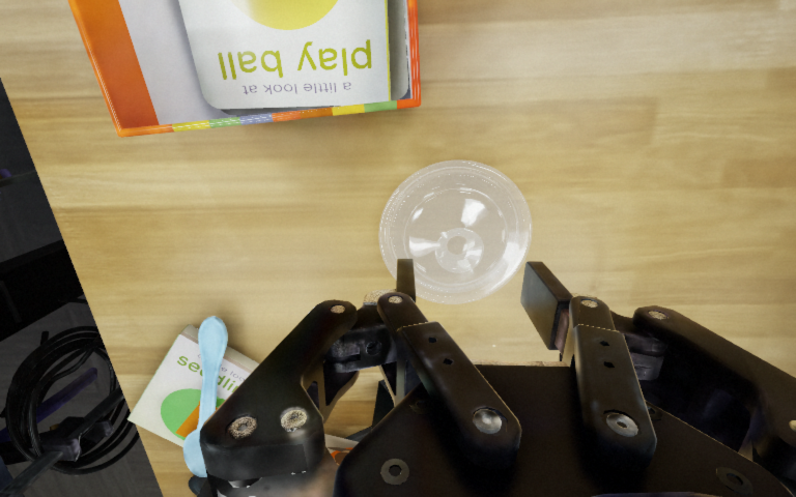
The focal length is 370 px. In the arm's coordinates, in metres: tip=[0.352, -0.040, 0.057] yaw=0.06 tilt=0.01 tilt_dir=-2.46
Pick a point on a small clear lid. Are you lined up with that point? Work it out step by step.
Small clear lid: pixel (467, 260)
Spot straight below the gripper: (457, 248)
Offset right in the picture ≈ 0.007 m
Offset up in the picture ≈ -0.006 m
Picture right, in the arm's axes = (cos(yaw), sin(yaw)) = (cos(0.06), sin(0.06)) = (0.998, 0.060)
Picture up, in the arm's axes = (-sin(yaw), cos(yaw)) = (-0.060, 0.998)
Move = offset right × picture right + offset up × picture up = 0.007 × (0.998, 0.060) + (-0.006) × (-0.060, 0.998) = (0.007, -0.006) m
New position = tip + move = (0.352, -0.040) + (0.007, -0.006) = (0.359, -0.046) m
Length of the move = √(0.007² + (-0.006)²) = 0.009 m
Lined up (within 0.02 m)? 0.009 < 0.02, so yes
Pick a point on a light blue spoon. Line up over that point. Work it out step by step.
Light blue spoon: pixel (210, 357)
Spot straight below the gripper: (457, 248)
Offset right in the picture ≈ -0.164 m
Offset up in the picture ≈ -0.093 m
Picture right, in the arm's axes = (cos(yaw), sin(yaw)) = (cos(0.06), sin(0.06)) = (0.998, 0.060)
Picture up, in the arm's axes = (-sin(yaw), cos(yaw)) = (-0.060, 0.998)
Move = offset right × picture right + offset up × picture up = -0.164 × (0.998, 0.060) + (-0.093) × (-0.060, 0.998) = (-0.158, -0.103) m
New position = tip + move = (0.352, -0.040) + (-0.158, -0.103) = (0.194, -0.143) m
Length of the move = √((-0.158)² + (-0.103)²) = 0.189 m
Lined up to begin with (within 0.02 m)? 0.189 ≥ 0.02, so no
